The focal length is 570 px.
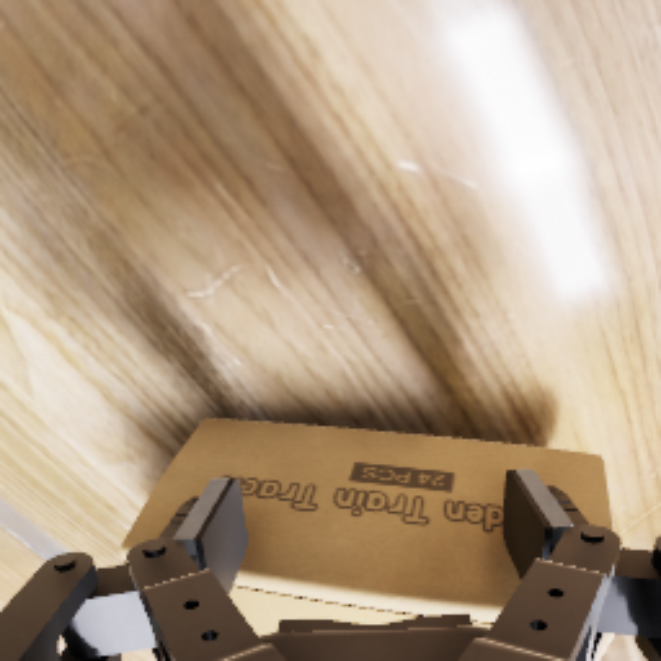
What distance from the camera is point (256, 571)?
0.14 meters

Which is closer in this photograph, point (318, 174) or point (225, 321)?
point (318, 174)

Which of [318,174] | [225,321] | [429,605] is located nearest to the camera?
[429,605]

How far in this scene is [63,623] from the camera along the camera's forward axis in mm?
84

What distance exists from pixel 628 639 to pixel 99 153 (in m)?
0.39

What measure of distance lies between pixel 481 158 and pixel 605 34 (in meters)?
0.05

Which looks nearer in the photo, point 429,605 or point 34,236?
point 429,605

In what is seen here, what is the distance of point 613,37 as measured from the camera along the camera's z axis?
0.13 metres

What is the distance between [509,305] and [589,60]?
8.2cm

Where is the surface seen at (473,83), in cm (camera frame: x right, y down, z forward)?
(3.6, -6.9, 14.5)

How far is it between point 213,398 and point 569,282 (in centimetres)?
13.0

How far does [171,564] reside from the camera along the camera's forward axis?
0.10 metres

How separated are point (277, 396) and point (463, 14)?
0.455 feet

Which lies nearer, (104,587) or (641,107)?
(104,587)

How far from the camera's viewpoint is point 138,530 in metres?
0.16

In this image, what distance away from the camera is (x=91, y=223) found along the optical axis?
17.1cm

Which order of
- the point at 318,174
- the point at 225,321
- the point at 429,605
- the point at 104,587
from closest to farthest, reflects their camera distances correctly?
1. the point at 104,587
2. the point at 429,605
3. the point at 318,174
4. the point at 225,321

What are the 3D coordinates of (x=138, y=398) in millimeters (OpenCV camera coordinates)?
(-73, 23, 207)

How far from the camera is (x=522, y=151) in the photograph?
6.05 inches

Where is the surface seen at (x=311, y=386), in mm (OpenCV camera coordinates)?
(-7, 19, 201)

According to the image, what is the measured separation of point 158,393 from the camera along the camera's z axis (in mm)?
205

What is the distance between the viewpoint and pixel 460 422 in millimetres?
207

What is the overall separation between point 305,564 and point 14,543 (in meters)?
0.21
